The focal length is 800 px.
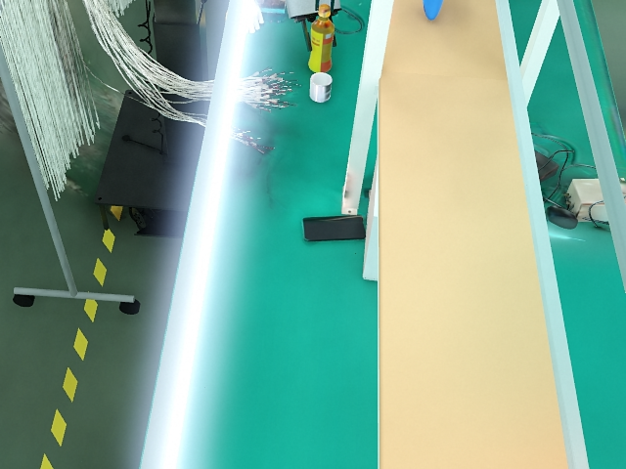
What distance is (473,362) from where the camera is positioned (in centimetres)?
133.0

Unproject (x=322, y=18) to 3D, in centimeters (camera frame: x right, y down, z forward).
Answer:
(2.7, -62.3, 230.8)

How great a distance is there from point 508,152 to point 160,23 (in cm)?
120.4

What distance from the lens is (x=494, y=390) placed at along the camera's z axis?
4.266 feet

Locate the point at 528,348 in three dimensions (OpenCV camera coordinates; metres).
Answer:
(0.364, 0.192, 1.353)

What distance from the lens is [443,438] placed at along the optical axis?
124.3 cm

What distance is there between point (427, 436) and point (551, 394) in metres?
0.22

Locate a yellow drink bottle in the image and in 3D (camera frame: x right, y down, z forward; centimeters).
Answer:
(319, 34), at (1.8, -58.1, 232.9)

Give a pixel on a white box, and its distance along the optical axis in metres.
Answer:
[582,196], 2.097 metres

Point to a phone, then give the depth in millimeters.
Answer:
(351, 227), 2067 millimeters

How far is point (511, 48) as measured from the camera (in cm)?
127.0

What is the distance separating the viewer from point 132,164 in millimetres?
2799

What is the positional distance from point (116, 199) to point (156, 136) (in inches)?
12.68

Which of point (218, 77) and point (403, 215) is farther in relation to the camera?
point (403, 215)

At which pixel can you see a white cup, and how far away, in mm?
(321, 86), 2323 mm

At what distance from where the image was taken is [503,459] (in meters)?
1.23

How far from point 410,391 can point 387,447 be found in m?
0.11

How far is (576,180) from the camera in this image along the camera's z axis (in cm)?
213.3

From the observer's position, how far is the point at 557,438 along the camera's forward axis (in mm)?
1254

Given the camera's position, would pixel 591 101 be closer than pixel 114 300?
Yes

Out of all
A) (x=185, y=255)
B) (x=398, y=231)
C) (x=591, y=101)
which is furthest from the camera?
(x=398, y=231)
